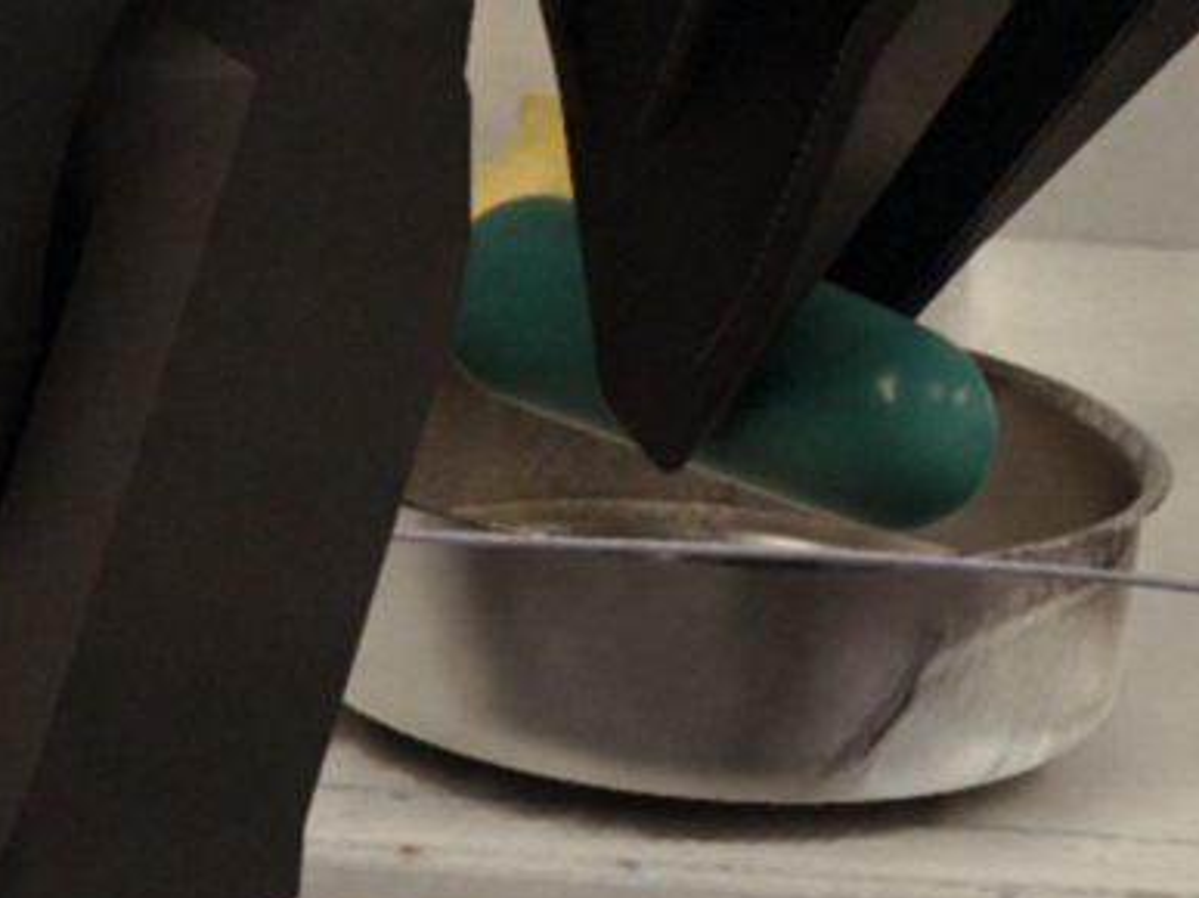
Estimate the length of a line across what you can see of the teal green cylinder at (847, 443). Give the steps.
True span ≈ 2.3 cm
Endpoints: (815, 513), (907, 316)
Span in pixels = √((907 - 815)² + (513 - 316)²) = 217 px
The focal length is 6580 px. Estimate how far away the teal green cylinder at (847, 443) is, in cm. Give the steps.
Distance = focal length · true span / span in pixels = 6580 · 2.3 / 217 = 69.7 cm
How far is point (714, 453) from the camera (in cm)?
70.2
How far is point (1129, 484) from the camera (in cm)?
71.5
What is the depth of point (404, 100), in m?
0.388
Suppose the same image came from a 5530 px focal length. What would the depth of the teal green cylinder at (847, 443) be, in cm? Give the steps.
Distance = focal length · true span / span in pixels = 5530 · 2.3 / 217 = 58.6 cm
